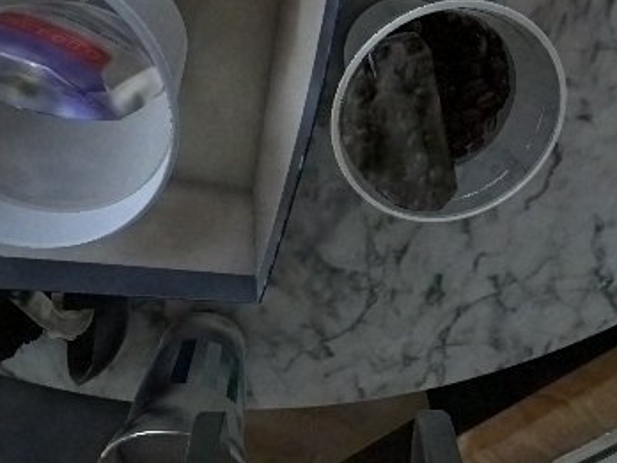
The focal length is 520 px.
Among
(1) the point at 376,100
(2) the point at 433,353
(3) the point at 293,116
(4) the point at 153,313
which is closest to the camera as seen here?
(1) the point at 376,100

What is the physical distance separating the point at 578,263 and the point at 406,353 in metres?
0.158

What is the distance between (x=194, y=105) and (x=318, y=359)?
24.4 centimetres

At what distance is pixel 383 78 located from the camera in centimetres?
20.3

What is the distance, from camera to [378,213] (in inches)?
14.87

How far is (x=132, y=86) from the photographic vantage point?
0.748ft

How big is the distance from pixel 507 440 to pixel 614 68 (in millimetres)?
409

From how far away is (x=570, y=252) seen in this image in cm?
40.3

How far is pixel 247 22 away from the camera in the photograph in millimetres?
299

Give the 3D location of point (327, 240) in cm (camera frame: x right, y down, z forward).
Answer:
(1.4, 0.6, 38.9)

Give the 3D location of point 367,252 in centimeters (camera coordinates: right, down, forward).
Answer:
(4.5, 1.6, 39.6)

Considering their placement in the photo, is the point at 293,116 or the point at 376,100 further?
the point at 293,116

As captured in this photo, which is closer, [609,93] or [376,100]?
[376,100]

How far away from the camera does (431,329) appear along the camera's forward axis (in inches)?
17.37

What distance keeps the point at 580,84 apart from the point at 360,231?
0.581ft

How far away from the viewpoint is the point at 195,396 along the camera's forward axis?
345mm

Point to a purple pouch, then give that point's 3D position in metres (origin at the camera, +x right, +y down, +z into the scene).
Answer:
(59,70), at (-0.098, -0.064, 0.198)

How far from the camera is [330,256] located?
397 millimetres

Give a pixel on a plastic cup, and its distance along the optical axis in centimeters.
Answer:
(408, 156), 22.2 centimeters
